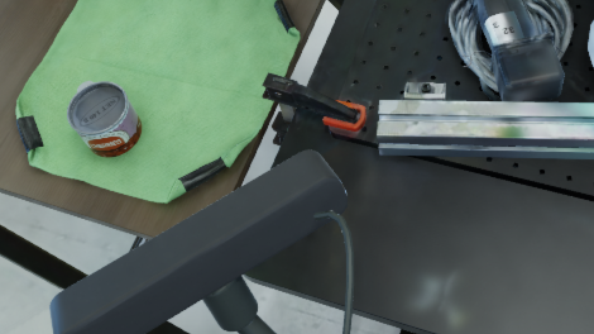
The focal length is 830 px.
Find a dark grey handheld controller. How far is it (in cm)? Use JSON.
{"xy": [532, 66], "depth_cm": 77.7}
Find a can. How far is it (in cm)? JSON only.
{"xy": [106, 143], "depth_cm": 89.5}
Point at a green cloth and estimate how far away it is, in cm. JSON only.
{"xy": [192, 124], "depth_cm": 93.7}
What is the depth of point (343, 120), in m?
0.823
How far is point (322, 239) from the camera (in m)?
0.775
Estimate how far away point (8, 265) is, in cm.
162.1
